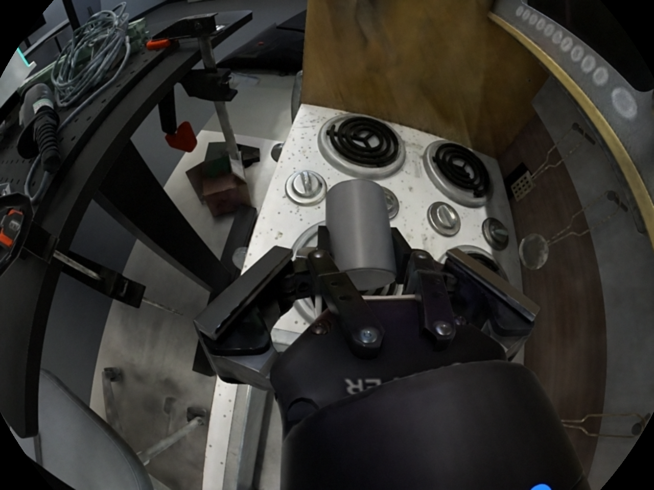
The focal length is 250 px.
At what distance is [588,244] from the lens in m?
0.183

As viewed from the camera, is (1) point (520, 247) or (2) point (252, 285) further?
(1) point (520, 247)

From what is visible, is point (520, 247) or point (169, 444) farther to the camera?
point (169, 444)

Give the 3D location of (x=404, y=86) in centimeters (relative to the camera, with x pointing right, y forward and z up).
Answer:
(11.8, 32.1, 24.2)

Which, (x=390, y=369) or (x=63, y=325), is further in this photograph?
(x=63, y=325)

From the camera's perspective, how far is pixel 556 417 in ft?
0.087

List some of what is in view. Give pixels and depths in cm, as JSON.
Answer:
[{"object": "spatula", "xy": [530, 179], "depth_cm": 24.6}, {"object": "stove knob", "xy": [301, 185], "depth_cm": 30.1}, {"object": "coiled grey cable", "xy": [110, 57], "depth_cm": 14.5}, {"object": "carton", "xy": [227, 192], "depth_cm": 80.0}]

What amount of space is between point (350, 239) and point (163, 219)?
1.172 ft

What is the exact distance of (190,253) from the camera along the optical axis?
18.74 inches

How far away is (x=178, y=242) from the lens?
0.416 meters

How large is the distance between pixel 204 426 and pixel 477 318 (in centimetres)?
87.5

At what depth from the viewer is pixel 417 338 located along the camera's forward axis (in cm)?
7.7

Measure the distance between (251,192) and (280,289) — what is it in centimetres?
91.1

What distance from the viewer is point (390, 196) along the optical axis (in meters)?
0.300

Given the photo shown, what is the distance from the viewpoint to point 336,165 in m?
0.326

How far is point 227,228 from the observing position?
880mm

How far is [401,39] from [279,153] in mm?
259

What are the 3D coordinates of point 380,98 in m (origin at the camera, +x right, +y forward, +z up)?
(0.086, 0.350, 0.234)
